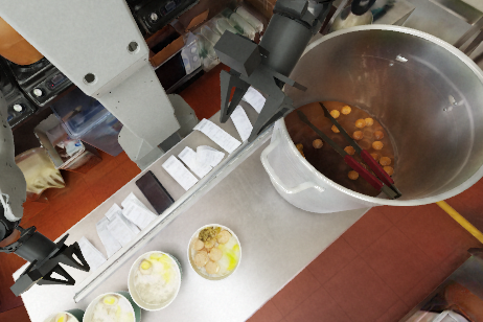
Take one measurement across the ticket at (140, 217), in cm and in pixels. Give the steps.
Actual span ≈ 10.4 cm
Endpoints: (126, 206), (149, 223)
Apparent span = √((149 − 126)² + (223 − 206)²) = 29 px
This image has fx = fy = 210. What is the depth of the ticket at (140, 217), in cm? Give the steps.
Depth = focal length × actual span ÷ apparent span = 210 × 10.4 ÷ 29 = 75.3 cm
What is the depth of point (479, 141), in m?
0.377
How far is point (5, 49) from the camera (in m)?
0.936
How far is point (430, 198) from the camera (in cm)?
33.9
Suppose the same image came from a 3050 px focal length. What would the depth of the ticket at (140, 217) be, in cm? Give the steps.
Depth = focal length × actual span ÷ apparent span = 3050 × 10.4 ÷ 29 = 1093.8 cm
